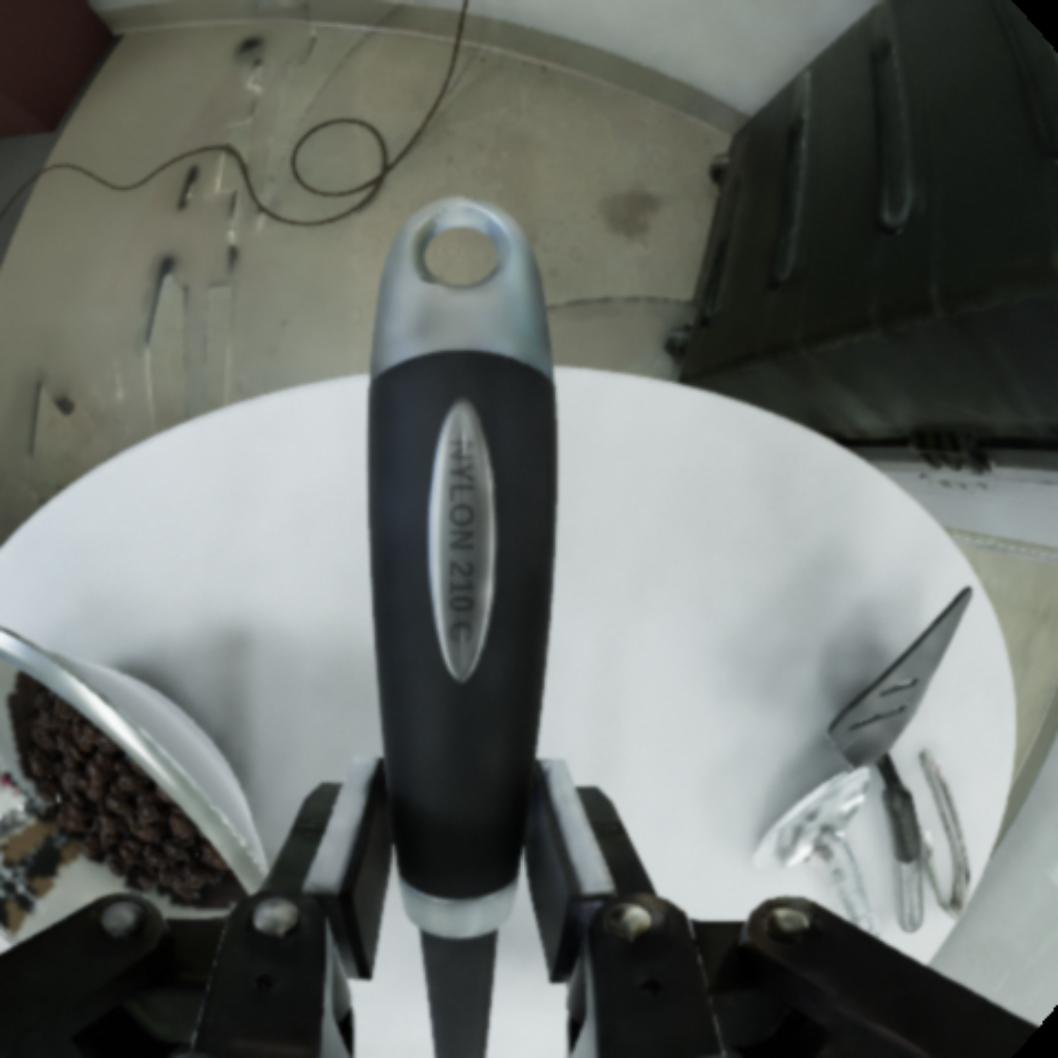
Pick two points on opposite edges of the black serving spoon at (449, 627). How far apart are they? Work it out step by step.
Real size ≈ 2.7 cm
Endpoints: (372, 627), (551, 627)
Size in the image = 551 - 372 = 179 px
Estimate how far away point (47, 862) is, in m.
0.17
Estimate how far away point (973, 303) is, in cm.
23.1
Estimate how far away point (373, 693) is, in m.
0.19
